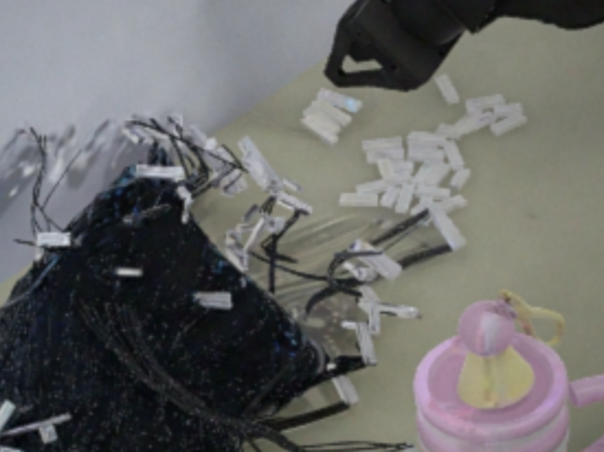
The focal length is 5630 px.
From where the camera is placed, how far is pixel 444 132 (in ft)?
12.456

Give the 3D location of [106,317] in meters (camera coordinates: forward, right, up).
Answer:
(3.604, -0.125, -0.058)

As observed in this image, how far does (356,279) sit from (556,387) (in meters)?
0.281

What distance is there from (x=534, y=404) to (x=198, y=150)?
0.434 m

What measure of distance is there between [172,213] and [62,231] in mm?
74

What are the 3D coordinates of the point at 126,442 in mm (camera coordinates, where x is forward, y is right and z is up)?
(3526, -110, -136)

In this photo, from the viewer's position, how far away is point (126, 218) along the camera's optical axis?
3.638m

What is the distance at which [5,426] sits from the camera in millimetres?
3499

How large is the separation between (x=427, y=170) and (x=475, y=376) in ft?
1.397

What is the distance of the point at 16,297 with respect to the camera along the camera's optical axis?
3598 millimetres

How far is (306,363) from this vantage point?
3.634 metres

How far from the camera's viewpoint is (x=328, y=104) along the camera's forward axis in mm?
3824

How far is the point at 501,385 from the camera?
11.029 ft

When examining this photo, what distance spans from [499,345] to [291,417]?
0.286 m

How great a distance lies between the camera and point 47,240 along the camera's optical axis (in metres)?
3.610

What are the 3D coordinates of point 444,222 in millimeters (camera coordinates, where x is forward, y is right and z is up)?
(3709, 94, 2)

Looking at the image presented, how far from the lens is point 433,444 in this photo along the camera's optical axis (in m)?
3.384

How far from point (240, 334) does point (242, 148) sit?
0.395 feet
